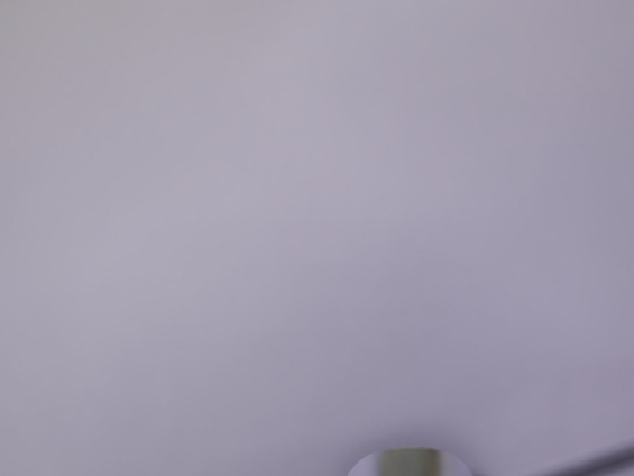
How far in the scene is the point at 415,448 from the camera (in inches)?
3.89

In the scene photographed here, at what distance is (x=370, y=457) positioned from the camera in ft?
0.33

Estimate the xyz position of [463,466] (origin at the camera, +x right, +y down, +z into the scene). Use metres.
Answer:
(0.018, 0.028, 0.100)

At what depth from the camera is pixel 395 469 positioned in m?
0.10

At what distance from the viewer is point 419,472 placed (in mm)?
96

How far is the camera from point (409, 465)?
9.7 centimetres

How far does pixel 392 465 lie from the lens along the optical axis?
0.10 meters

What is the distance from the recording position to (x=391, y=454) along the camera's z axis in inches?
3.88

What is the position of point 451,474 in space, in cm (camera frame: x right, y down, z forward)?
(1.6, 2.8, 9.7)

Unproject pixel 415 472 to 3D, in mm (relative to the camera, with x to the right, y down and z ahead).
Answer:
(12, 28, 96)

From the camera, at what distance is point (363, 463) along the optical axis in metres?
0.10

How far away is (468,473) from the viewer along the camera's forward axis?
0.329 feet
